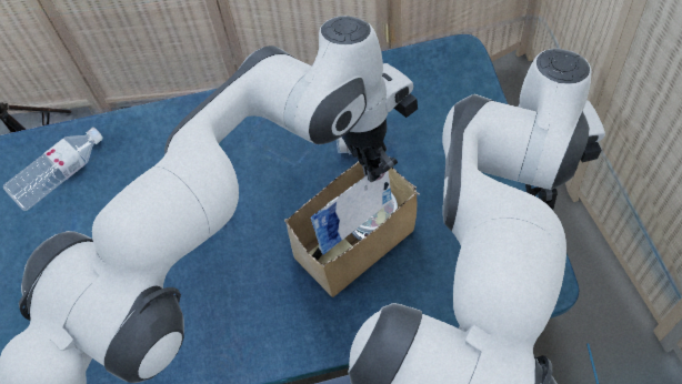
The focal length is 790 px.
Looking through the camera, point (428,349) is about 0.8 m away.
Looking through the camera, the dark stand at pixel (1,110) is about 2.2 m away.
For point (621,33) versus point (613,200), closer to the camera is point (621,33).
In camera coordinates, the clear plastic bottle at pixel (47,179) has a depth of 1.7 m.
From the viewpoint of this photo, point (30,14) is 2.3 m away.
